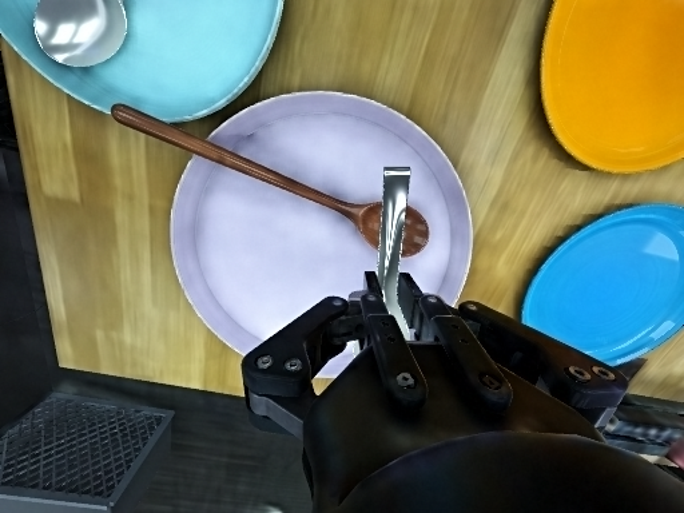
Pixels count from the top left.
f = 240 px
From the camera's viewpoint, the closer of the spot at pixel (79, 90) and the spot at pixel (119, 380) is the spot at pixel (79, 90).
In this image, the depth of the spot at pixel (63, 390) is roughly 119.9 centimeters.
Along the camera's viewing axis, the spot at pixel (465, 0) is 15.8 centimeters out.
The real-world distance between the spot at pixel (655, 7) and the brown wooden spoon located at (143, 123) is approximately 34.5 centimeters.
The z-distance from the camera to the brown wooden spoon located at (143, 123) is 14.7 centimeters.
